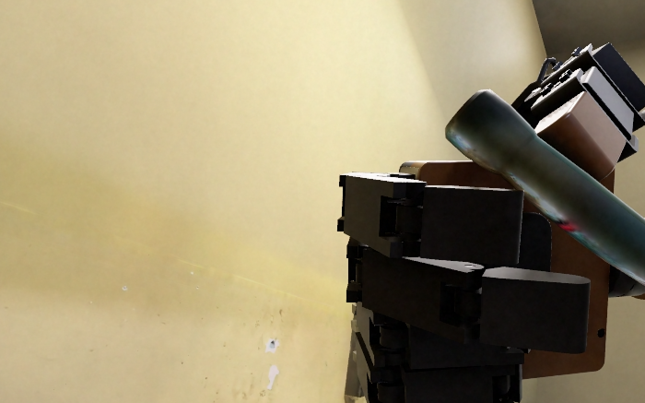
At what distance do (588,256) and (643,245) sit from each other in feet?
0.47

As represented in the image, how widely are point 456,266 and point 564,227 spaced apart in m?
0.04

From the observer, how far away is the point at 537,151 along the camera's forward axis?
145mm

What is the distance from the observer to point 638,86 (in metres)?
0.21

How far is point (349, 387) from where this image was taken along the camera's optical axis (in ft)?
2.28

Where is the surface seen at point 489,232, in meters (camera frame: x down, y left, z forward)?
(0.010, -0.052, 0.143)

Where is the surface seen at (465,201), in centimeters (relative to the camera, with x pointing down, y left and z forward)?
(0.0, -4.4, 14.3)

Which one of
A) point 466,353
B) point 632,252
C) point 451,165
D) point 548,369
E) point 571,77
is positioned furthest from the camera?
point 548,369

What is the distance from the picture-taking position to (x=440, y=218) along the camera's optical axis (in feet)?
0.48

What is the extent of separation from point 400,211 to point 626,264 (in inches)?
2.71

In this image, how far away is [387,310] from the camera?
185 millimetres

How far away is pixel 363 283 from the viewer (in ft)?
0.64

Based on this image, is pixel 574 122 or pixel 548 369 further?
pixel 548 369

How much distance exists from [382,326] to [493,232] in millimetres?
85

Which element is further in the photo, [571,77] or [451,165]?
[451,165]

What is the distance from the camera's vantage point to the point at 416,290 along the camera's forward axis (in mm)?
173

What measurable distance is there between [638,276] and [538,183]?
40 mm

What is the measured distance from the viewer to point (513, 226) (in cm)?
14.2

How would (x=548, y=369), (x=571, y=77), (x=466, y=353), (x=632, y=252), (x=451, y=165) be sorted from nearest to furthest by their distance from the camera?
(x=632, y=252) → (x=571, y=77) → (x=466, y=353) → (x=451, y=165) → (x=548, y=369)

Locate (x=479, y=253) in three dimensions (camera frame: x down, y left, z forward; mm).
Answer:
(16, -49, 144)

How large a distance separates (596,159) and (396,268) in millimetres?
78

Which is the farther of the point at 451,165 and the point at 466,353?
the point at 451,165

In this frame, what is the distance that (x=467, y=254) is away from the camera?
14.5 centimetres
